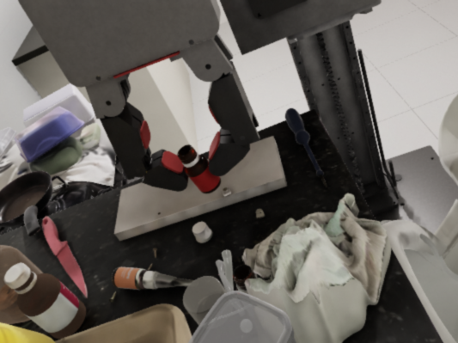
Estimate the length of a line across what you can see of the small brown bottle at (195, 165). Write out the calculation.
Real size: about 6.9 cm
Edges: (181, 147), (215, 189)
Size in the image = sqrt((215 - 181)^2 + (189 - 147)^2) = 54 px
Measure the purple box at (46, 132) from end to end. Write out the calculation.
Real size: about 14.8 cm
Edges: (19, 151), (73, 114)
Size in the image = sqrt((73 - 19)^2 + (151 - 114)^2) = 65 px
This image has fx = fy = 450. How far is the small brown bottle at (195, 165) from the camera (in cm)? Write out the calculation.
Depth = focal length * real size / size in the image = 450 * 6.9 / 54 = 57.5 cm
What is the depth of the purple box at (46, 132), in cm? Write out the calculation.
Depth = focal length * real size / size in the image = 450 * 14.8 / 65 = 102.5 cm
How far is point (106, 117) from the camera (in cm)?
51.9
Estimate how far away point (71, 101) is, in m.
1.134
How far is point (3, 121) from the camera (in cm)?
182.0
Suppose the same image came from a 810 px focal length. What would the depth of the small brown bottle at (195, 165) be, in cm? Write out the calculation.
Depth = focal length * real size / size in the image = 810 * 6.9 / 54 = 103.5 cm
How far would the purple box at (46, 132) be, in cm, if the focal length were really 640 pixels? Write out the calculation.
Depth = focal length * real size / size in the image = 640 * 14.8 / 65 = 145.7 cm
